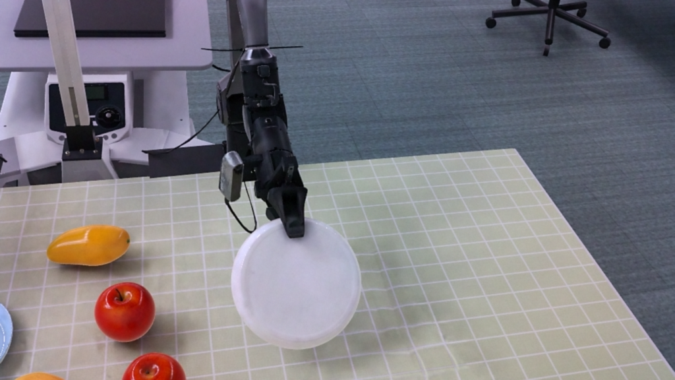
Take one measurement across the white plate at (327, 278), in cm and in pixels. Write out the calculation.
Real size ≈ 17.8 cm
Opposite edges: (231, 283), (361, 283)
Apparent size = 361 − 231 = 130 px
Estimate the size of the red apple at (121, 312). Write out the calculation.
Real size ≈ 7.9 cm
Opposite edges: (94, 312), (155, 312)
Apparent size = 155 − 94 = 61 px
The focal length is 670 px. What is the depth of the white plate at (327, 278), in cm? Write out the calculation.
Depth = focal length × real size / apparent size = 670 × 17.8 / 130 = 91.7 cm
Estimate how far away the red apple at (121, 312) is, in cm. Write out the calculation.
Depth = focal length × real size / apparent size = 670 × 7.9 / 61 = 86.8 cm
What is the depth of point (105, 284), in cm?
101.5
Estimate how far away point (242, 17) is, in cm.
100.0
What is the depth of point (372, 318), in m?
1.00
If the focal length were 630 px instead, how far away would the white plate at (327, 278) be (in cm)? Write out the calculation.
Depth = focal length × real size / apparent size = 630 × 17.8 / 130 = 86.3 cm
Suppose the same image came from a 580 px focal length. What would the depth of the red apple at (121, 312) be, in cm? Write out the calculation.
Depth = focal length × real size / apparent size = 580 × 7.9 / 61 = 75.1 cm
